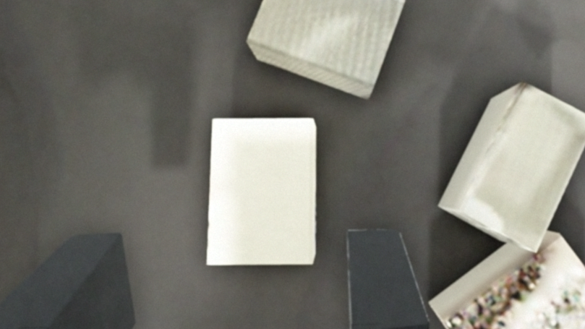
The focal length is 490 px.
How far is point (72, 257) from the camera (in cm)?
6.4
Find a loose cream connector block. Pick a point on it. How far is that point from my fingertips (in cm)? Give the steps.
Where the fingertips would meet: at (236, 282), depth ≈ 6.9 cm
Loose cream connector block: at (283, 179), depth ≈ 8.3 cm
Forward = object depth − fingertip depth = 8.3 − 6.9 = 1.4 cm
Right of the fingertips ≈ 0.5 cm
Down from the fingertips ≈ -1.2 cm
Straight-line distance = √(forward² + right² + down²) = √(1.4² + 0.5² + (-1.2)²) = 1.9 cm
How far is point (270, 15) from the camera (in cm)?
8.9
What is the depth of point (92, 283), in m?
0.061
